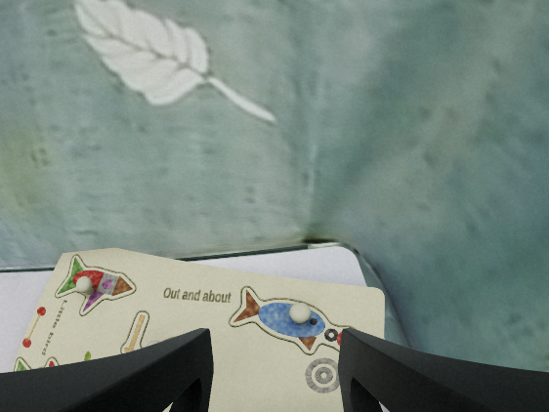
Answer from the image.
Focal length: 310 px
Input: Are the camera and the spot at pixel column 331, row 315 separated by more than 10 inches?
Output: no
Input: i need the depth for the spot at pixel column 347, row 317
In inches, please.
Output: 6.3 inches
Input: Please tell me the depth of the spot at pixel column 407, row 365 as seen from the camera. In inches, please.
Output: 1.5 inches
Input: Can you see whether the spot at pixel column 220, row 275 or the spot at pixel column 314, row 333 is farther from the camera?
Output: the spot at pixel column 220, row 275
